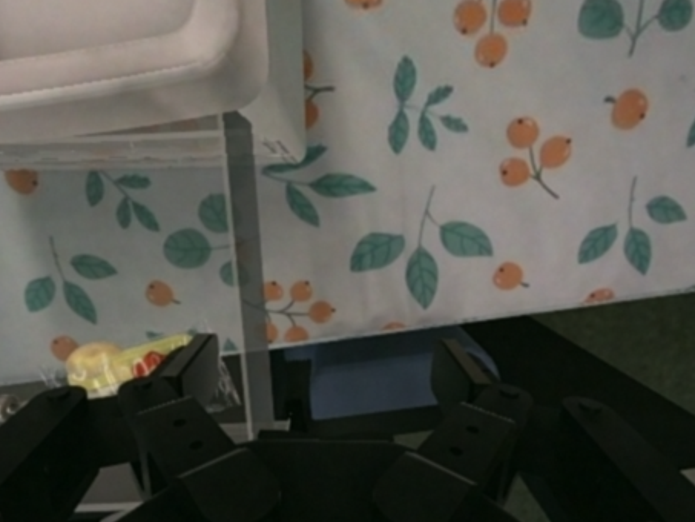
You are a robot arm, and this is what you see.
Question: I'd like to know which is nearer the camera: the spot at pixel column 649, row 275 or the spot at pixel column 152, row 33.
Answer: spot at pixel column 152, row 33

Question: How far is the spot at pixel column 428, row 165 from me, looking through this camera, in inches? Leave out the unit.
Answer: 11.2

Question: Let me know whether the spot at pixel column 329, row 28 is farther from the camera than 5.4 inches. (yes/no)
Answer: yes

Question: Report the point-to-point distance between the spot at pixel column 691, row 185 and the spot at pixel column 428, row 165. In inches, please. Leave out the unit.
Answer: 7.6

